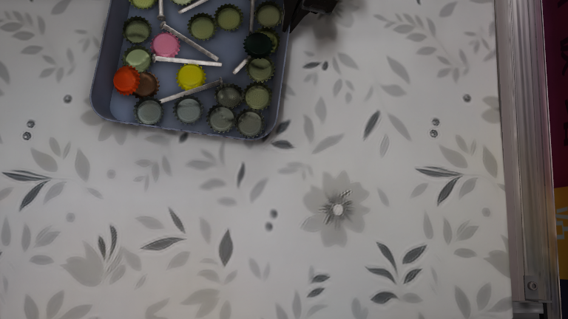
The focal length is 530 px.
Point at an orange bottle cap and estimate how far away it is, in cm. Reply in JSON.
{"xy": [125, 80], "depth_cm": 55.1}
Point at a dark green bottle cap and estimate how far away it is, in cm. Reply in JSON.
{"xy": [257, 43], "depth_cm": 56.2}
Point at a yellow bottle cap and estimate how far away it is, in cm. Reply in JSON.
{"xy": [186, 78], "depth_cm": 56.1}
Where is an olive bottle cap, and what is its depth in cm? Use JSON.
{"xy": [138, 33], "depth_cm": 57.3}
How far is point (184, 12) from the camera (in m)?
0.581
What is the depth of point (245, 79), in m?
0.570
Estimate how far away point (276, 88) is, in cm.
54.7
